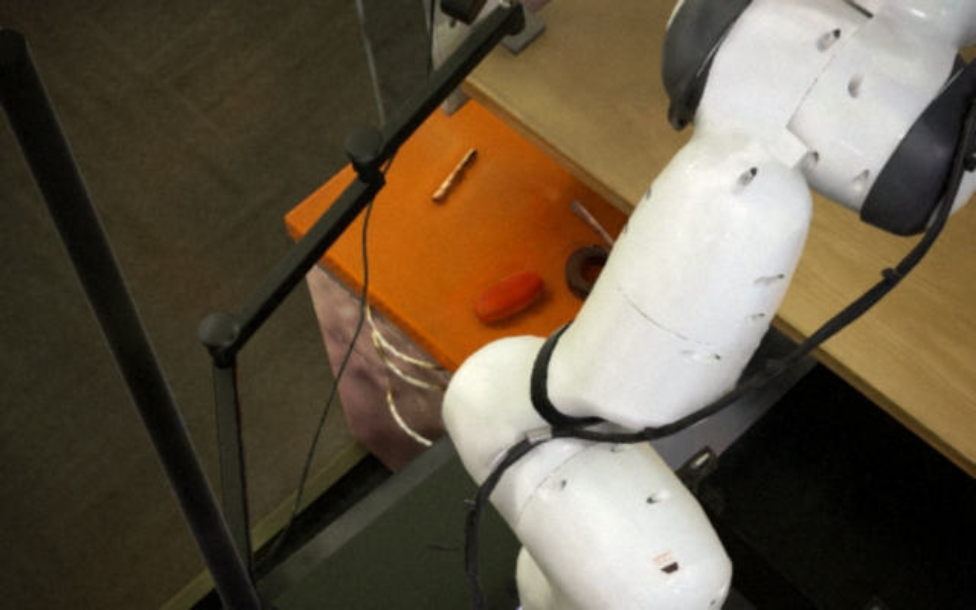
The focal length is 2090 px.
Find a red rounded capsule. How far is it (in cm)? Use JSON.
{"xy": [510, 296], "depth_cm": 233.3}
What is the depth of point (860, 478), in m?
2.817
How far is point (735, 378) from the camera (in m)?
1.329
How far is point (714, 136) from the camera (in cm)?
127.2
